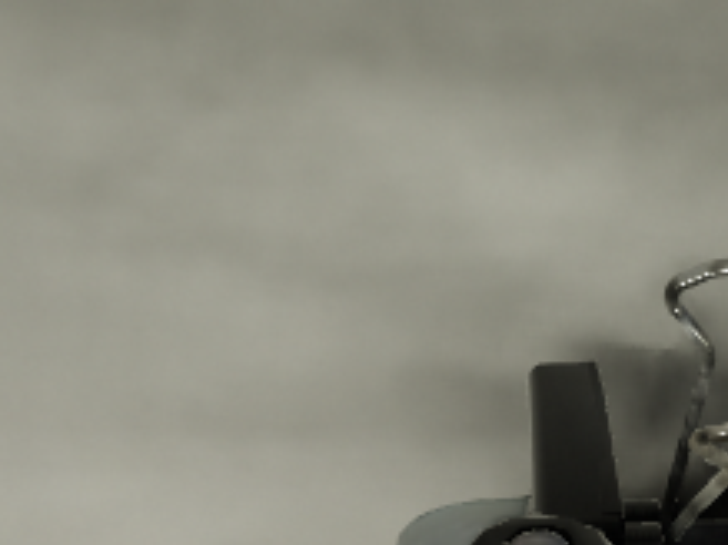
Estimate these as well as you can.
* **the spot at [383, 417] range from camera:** 19 cm
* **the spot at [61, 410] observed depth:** 19 cm
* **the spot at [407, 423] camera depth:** 19 cm
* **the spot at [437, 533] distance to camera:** 14 cm
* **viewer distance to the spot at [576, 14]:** 15 cm
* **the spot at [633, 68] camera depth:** 15 cm
